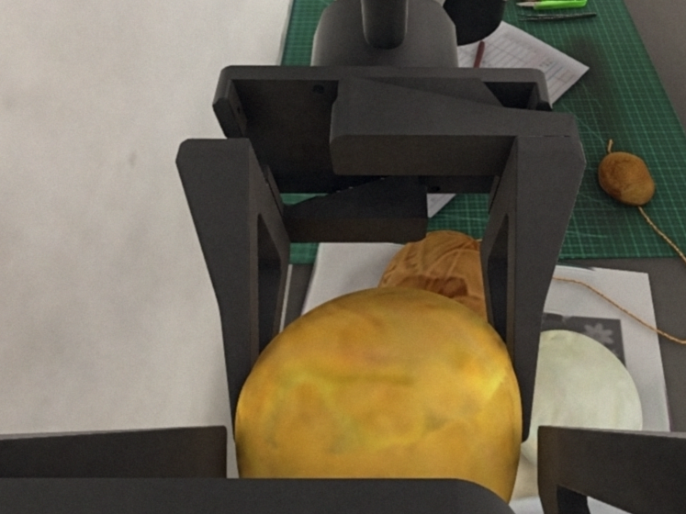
Operator: Shift needed to aim at the spot at <404, 235>, excluding any forward motion? (in m) Digits only. Use signs: + is right and down.
Robot: (+0.004, -0.044)
Operator: What's the straight-line gap from fingertip to the spot at <606, 367>? (in m) Digits only.
Robot: 0.297
Operator: what correction lines the end effector up with the spot at <136, 62>? horizontal and vertical
(in m) Digits only. Count right and down as positive.
Robot: (-0.156, -0.141)
Operator: What forward advance puts the fingertips level with the spot at <136, 62>? (in m) Digits only.
Robot: 0.187
Operator: Along the approach axis only, how far from the fingertips to the spot at <404, 235>? (in m) Digits only.
Robot: 0.081
